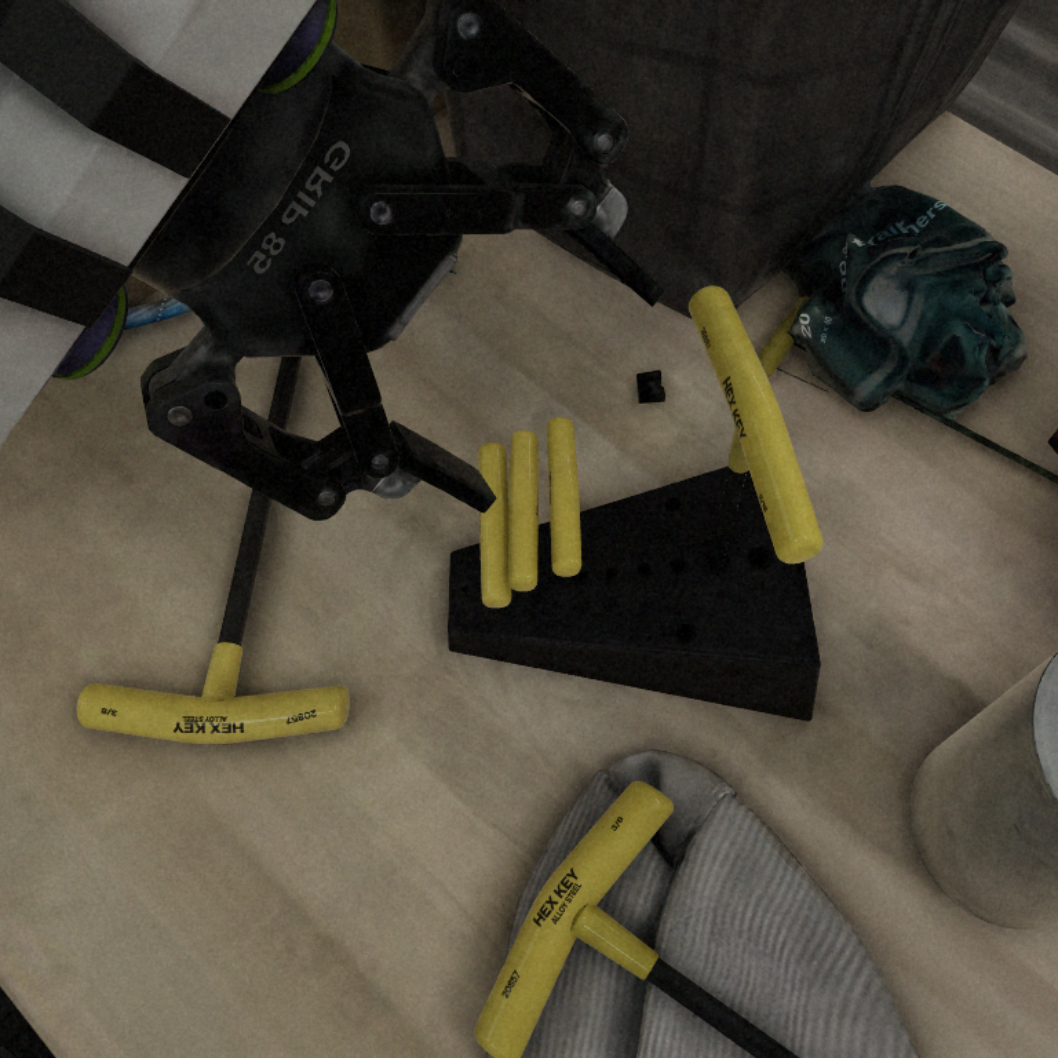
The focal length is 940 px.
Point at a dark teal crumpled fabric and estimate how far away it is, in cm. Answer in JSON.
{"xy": [882, 285], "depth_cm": 57.7}
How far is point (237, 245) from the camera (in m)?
0.21
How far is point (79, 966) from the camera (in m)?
0.43
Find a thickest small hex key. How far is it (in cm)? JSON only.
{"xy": [566, 511], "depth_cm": 41.3}
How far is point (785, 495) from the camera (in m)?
0.35
